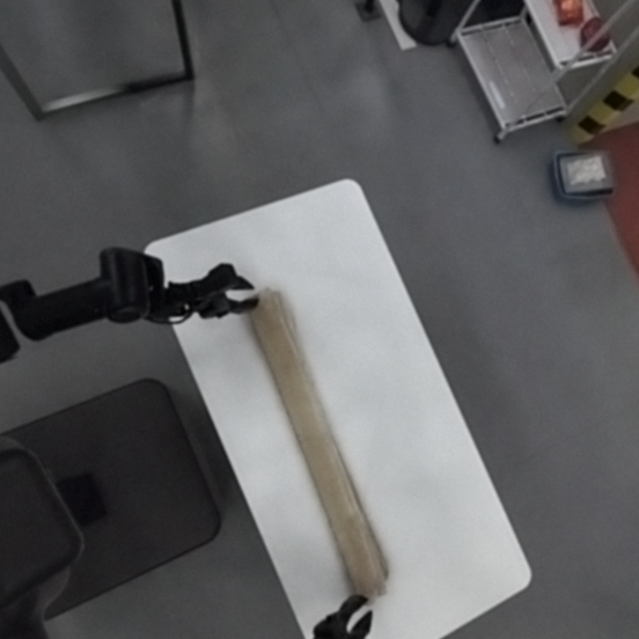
Q: Edge to edge, how wide is the blue bin @ (x=579, y=173)? Give it in meters.
A: 0.29
Q: If you measured from the camera, would the rack or the tan towel be closer?
A: tan towel
Q: Find the real distance, not the image one, between the post @ (x=432, y=10) and the tan towel @ (x=296, y=398). Give it in meters.
A: 2.12
